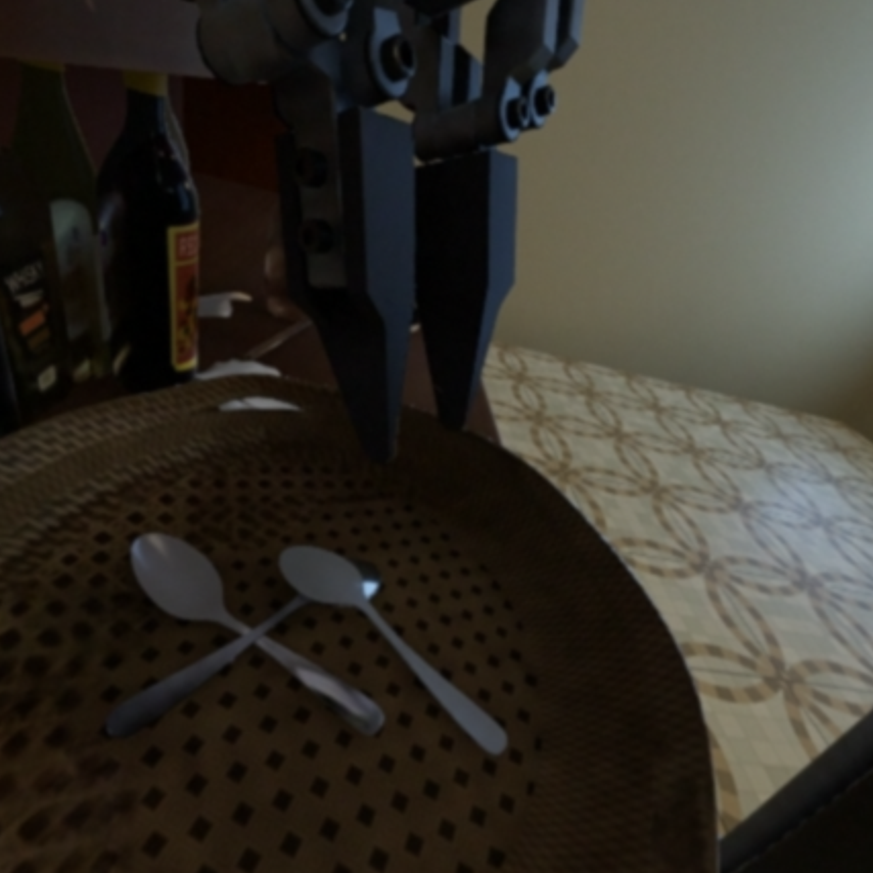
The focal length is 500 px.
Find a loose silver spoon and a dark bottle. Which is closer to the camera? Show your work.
Loose silver spoon: at (322, 577), depth ≈ 33.4 cm
Dark bottle: at (164, 293), depth ≈ 44.6 cm
Compare the depths: 33.4 < 44.6
Closer to the camera: loose silver spoon
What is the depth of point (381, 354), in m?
0.090
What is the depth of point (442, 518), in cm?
45.0
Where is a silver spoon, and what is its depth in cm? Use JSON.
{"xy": [135, 718], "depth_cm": 26.2}
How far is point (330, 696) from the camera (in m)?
0.293
